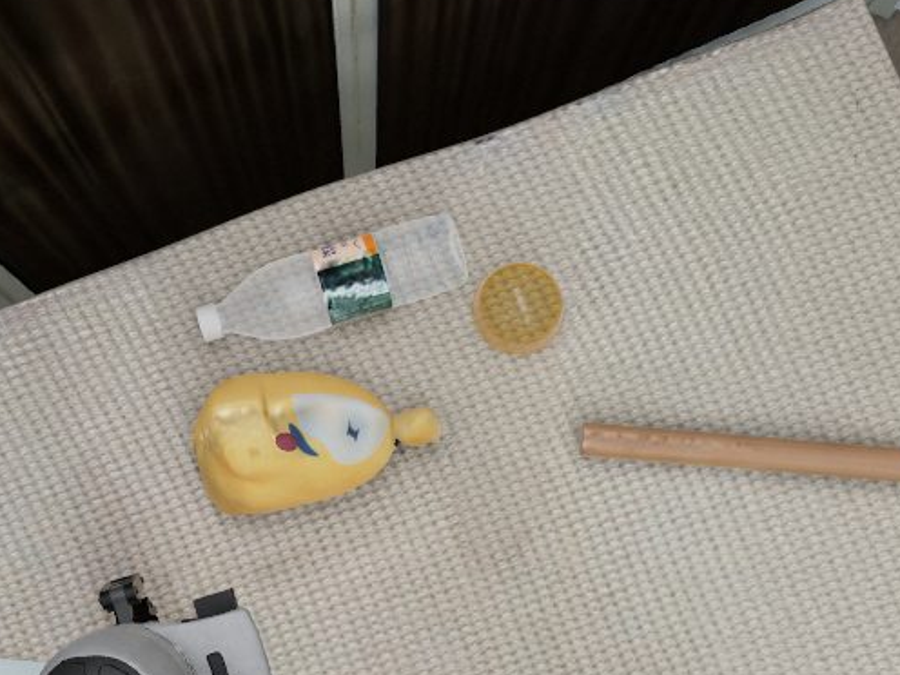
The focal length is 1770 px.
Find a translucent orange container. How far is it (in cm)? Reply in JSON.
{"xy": [505, 302], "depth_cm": 142.6}
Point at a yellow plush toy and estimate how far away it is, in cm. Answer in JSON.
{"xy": [298, 430], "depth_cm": 138.5}
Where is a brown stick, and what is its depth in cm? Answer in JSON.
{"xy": [848, 458], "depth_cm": 142.2}
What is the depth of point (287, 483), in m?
1.398
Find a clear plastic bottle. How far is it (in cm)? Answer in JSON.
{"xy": [352, 267], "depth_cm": 143.0}
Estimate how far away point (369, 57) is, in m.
1.600
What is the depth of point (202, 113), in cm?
158.5
